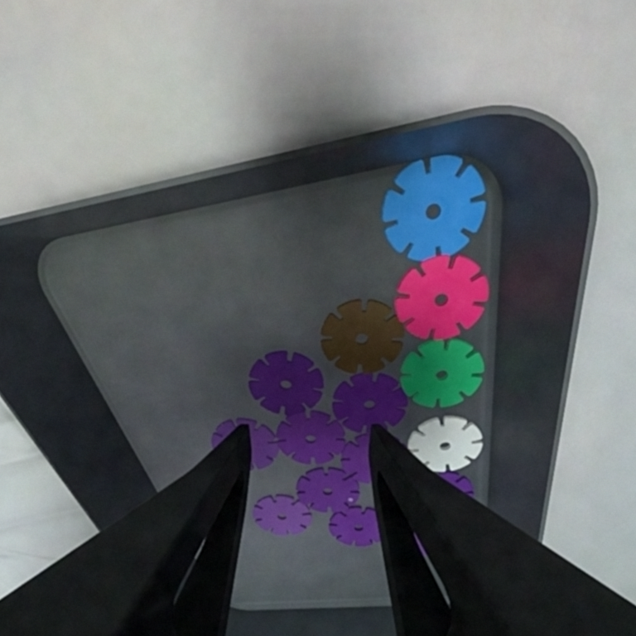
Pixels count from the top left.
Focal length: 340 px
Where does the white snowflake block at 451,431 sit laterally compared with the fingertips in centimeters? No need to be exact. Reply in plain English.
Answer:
Approximately 6 cm right.
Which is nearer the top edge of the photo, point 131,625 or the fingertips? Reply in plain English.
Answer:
The fingertips are closer to the top edge than point 131,625.
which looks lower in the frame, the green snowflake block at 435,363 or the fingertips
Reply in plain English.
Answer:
The fingertips are lower in the frame.
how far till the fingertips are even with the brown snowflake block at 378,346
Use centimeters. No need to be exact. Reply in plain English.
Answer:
3 cm from the fingertips.
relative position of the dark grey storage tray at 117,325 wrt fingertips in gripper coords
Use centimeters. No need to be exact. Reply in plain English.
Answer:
8 cm left, 2 cm up and 4 cm forward to get there.
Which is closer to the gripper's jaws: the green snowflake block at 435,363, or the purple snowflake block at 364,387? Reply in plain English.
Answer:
The purple snowflake block — that one's closer.
